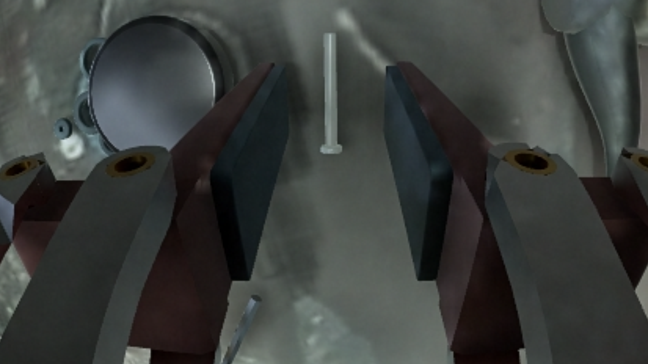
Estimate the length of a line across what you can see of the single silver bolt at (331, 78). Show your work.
Physical span ≈ 3.7 cm
Edges: (331, 33), (331, 153)
Span in pixels = 153 − 33 = 120 px
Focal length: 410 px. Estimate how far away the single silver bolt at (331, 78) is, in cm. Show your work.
Depth = focal length × physical span / span in pixels = 410 × 3.7 / 120 = 12.6 cm
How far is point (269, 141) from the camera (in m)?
0.08
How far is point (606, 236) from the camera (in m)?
0.03
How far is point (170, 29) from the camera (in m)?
0.10
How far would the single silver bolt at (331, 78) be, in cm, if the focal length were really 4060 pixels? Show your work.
Depth = focal length × physical span / span in pixels = 4060 × 3.7 / 120 = 125.2 cm
